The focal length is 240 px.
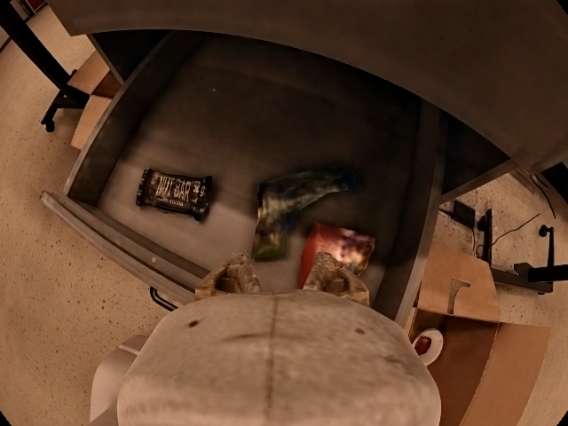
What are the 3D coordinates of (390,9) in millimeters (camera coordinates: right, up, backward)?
(65, 125, -98)

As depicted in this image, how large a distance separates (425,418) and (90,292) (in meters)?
1.01

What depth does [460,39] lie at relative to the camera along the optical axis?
0.299 ft

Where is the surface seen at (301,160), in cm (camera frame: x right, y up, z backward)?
(2.7, 8.2, -36.4)

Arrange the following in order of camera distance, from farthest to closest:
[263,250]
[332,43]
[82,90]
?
[82,90], [263,250], [332,43]

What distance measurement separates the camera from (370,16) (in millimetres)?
109

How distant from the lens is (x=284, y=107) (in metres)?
0.38

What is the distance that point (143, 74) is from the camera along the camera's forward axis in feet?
1.06

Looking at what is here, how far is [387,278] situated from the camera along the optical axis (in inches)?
12.34

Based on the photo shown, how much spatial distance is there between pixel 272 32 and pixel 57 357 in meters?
1.33

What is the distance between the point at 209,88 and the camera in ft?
1.29

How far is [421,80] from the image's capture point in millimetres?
139

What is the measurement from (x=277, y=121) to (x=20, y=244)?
139.0 centimetres

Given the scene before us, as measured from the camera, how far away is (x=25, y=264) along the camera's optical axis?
64.7 centimetres

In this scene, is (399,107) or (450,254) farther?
(450,254)

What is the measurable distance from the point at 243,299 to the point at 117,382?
1.992 feet

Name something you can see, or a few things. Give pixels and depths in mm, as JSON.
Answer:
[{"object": "snack bar", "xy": [157, 193], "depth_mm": 335}, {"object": "bag", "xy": [309, 186], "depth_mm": 323}]

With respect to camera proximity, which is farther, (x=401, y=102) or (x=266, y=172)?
(x=401, y=102)
